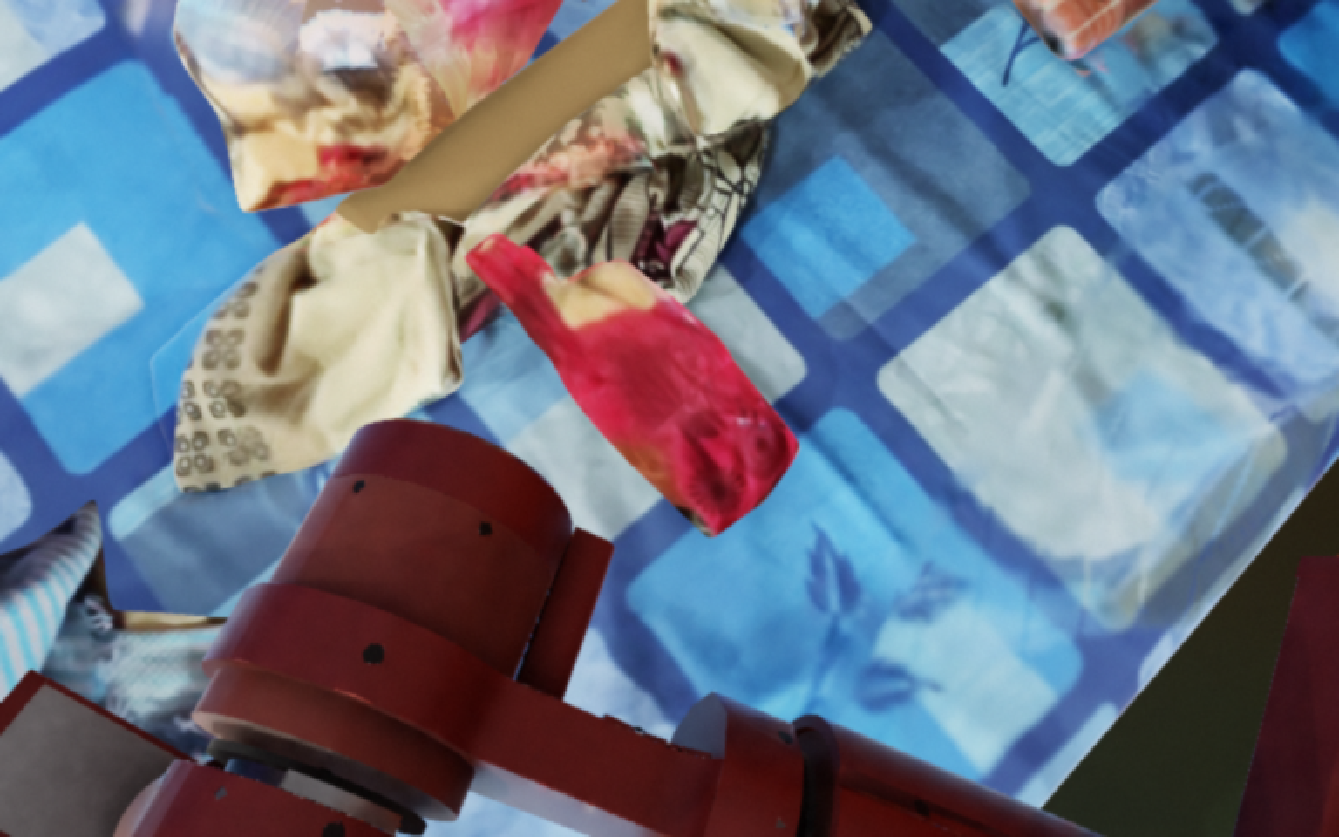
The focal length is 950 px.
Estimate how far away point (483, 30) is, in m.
0.573
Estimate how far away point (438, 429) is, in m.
0.216
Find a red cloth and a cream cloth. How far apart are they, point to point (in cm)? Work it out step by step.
Red cloth: pixel (734, 461), depth: about 53.0 cm
Cream cloth: pixel (227, 417), depth: about 55.9 cm
Offset in the image plane: about 29.7 cm
Depth offset = 55.9 - 53.0 = 2.9 cm
Distance = sqrt(offset in the image plane^2 + depth offset^2) = sqrt(29.7^2 + 2.9^2) = 29.8 cm
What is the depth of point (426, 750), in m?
0.188
